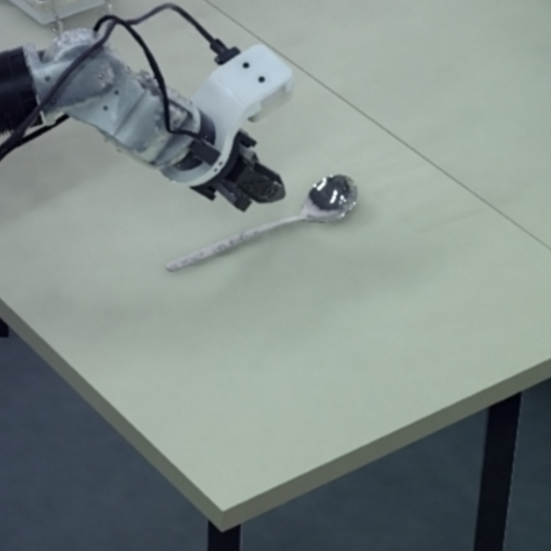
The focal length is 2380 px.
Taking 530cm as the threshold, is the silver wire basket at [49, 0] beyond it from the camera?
No
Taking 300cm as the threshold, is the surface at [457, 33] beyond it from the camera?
No
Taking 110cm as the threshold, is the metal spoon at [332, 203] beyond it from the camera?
Yes
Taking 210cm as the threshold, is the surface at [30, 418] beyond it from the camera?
Yes
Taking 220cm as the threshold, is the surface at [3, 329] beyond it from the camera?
Yes
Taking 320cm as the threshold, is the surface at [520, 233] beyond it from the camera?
No
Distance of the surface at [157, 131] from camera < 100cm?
No
